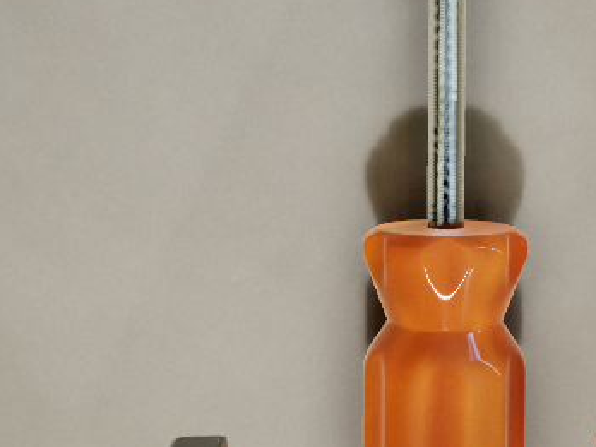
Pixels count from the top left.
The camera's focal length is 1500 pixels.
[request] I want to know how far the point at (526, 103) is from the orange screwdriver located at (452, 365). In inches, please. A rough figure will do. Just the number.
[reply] 2
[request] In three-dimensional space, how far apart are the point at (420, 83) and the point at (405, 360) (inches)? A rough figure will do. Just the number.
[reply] 2
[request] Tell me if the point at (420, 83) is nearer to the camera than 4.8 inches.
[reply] No.
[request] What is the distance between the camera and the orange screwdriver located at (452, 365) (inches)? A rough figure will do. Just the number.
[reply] 10
